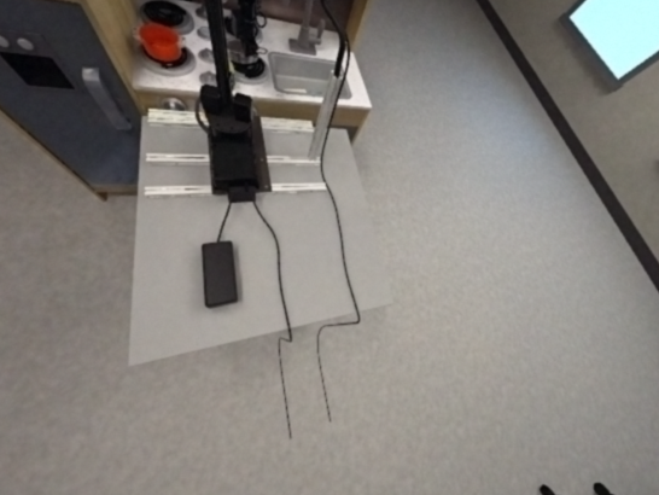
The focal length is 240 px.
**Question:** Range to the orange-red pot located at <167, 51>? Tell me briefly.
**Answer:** 61.6 centimetres, roughly.

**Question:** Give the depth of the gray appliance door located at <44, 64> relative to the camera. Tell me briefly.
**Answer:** 60.3 centimetres.

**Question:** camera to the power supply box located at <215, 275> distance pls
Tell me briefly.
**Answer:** Looks like 50.6 centimetres.

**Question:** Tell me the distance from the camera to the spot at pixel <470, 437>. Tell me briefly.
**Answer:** Close to 116.3 centimetres.

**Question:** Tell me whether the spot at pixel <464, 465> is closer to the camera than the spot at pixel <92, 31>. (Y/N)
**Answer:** N.

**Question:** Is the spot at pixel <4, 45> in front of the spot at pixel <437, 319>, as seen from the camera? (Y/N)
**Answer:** Y.

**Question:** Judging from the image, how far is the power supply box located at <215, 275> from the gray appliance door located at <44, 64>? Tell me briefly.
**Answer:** ~67.8 centimetres

